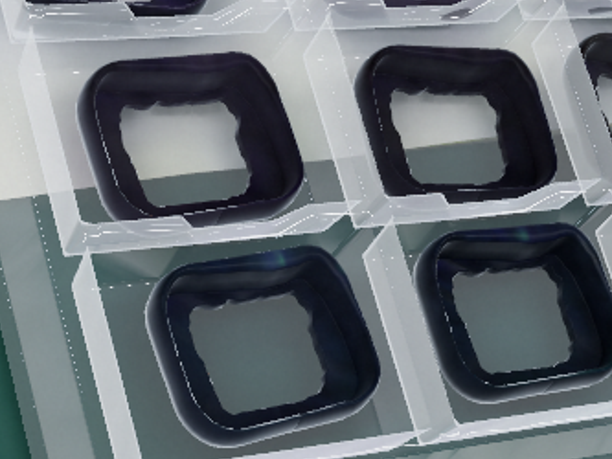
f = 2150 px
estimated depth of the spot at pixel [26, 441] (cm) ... 50.5
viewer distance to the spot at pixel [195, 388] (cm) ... 51.9
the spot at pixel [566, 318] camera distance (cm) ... 57.3
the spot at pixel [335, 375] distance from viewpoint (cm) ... 53.6
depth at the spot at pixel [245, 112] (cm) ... 55.9
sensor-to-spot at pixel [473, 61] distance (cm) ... 58.4
